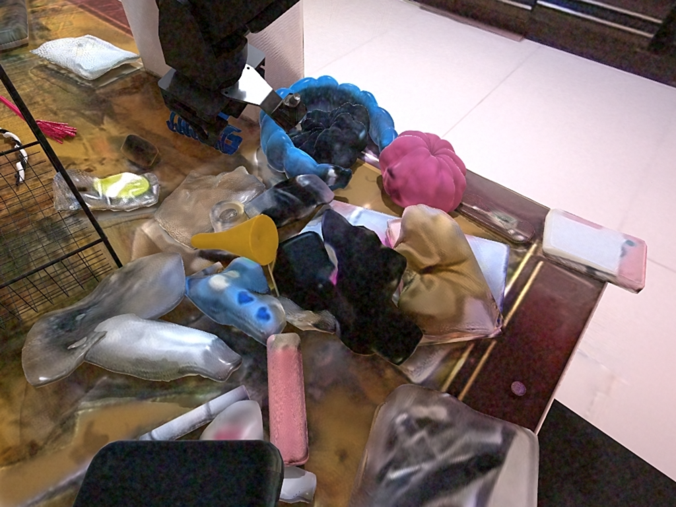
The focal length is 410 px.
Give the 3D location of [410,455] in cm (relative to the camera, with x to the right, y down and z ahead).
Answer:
(5.0, 13.8, 28.2)

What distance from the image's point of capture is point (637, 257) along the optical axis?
1.424 ft

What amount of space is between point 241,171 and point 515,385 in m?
0.355

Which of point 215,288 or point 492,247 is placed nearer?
point 215,288

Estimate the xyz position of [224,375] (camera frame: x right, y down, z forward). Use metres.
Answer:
(-0.089, 0.095, 0.323)

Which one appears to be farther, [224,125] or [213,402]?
[224,125]

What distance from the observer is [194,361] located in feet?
1.055

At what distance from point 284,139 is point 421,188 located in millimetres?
164

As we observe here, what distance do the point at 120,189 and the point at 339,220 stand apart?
0.267m

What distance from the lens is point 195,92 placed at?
0.412 m

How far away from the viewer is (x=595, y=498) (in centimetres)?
52.5

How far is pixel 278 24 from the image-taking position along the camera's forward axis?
0.517 m

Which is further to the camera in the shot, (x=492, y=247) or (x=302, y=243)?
(x=492, y=247)

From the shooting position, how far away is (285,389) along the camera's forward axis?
1.008 ft

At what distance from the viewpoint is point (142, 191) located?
464 millimetres

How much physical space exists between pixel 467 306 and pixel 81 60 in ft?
2.100

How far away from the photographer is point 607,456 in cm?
55.6

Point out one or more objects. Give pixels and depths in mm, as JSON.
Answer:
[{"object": "pink rectangular bar", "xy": [284, 368], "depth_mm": 314}, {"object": "white pack", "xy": [88, 51], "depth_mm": 623}, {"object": "black wire rack", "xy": [59, 166], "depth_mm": 305}, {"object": "golden crumpled fabric", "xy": [455, 294], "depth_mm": 355}, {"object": "pink ribbed ball", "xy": [432, 162], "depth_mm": 453}]
